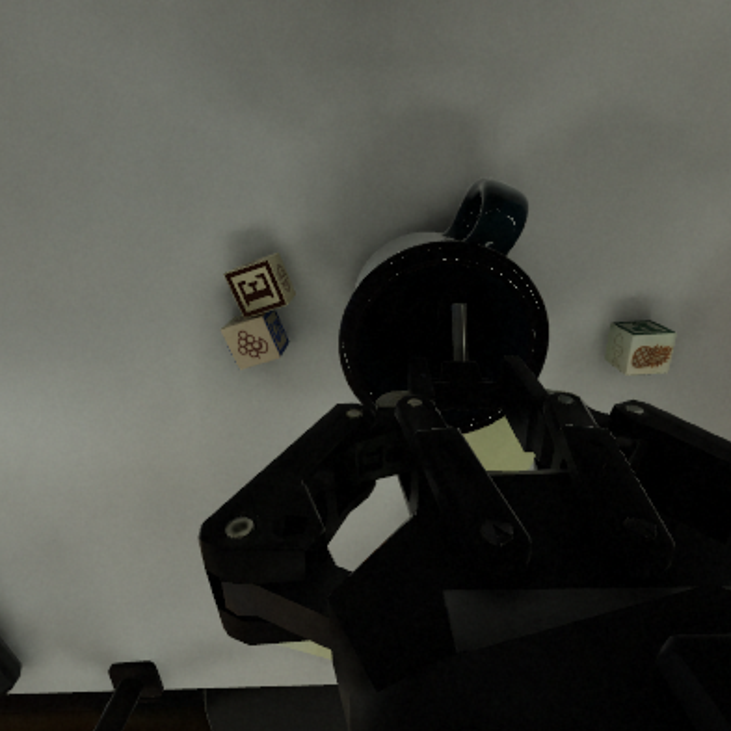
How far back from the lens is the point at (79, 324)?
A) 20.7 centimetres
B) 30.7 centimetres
B) 30.7 centimetres
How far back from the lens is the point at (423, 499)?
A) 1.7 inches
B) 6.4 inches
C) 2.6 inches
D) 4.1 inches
D) 4.1 inches
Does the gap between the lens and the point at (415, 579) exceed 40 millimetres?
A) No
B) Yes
B) Yes
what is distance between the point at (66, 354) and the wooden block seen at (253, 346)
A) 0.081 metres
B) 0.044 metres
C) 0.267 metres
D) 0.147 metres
D) 0.147 metres
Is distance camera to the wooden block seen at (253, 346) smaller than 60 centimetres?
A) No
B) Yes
B) Yes
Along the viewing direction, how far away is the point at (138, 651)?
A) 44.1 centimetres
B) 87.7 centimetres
A) 44.1 centimetres
